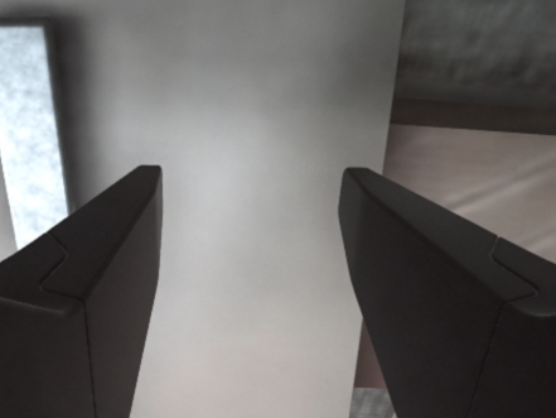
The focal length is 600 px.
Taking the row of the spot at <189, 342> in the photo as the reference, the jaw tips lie above it.
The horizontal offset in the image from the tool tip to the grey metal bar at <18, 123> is 4.8 cm to the left.
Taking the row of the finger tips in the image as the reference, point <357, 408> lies below it.
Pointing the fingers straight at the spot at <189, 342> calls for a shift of 1.3 cm to the left and 5.9 cm down.
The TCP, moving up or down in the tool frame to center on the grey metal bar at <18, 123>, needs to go 0.7 cm up.
